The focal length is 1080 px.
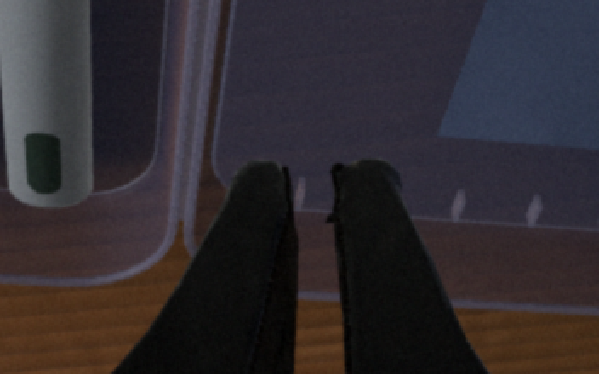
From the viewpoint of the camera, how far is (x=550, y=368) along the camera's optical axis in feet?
0.809

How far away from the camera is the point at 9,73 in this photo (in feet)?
0.491

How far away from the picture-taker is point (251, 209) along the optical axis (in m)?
0.101

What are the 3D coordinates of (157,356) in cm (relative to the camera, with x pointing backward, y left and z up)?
(-8.0, 1.0, -1.2)

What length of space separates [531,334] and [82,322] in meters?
0.096

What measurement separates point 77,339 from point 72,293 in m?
0.017

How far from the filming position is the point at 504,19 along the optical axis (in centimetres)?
15.9

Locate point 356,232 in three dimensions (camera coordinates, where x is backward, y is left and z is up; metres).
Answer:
(-0.096, -0.005, -0.004)

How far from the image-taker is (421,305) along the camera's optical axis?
0.280ft

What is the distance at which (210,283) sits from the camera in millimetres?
89

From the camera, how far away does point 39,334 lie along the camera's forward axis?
229mm

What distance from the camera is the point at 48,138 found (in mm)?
157

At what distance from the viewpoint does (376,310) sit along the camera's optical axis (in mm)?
85

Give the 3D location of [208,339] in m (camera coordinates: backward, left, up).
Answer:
(-0.082, 0.007, -0.011)
